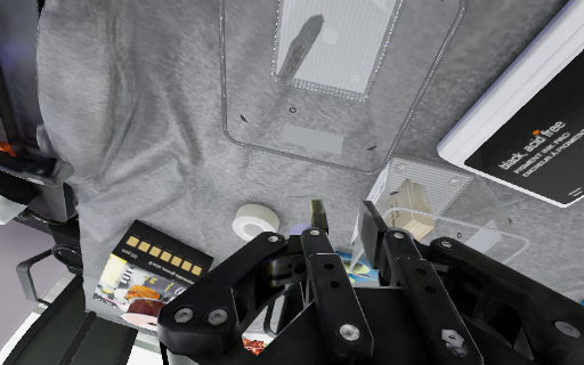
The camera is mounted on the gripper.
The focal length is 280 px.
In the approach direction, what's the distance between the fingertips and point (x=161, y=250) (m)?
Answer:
Around 0.192 m to go.
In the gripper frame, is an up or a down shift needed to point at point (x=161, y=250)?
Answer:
Move the gripper down.
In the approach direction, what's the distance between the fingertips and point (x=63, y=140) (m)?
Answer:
Around 0.134 m to go.
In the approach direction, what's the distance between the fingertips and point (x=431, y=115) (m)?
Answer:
Around 0.076 m to go.
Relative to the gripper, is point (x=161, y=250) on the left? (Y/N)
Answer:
Y.
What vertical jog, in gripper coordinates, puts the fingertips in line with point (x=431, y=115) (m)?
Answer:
Move 0.050 m up.
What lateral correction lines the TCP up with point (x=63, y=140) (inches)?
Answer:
Probably 10.8 in to the left.
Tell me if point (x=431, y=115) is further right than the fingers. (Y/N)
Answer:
Y.
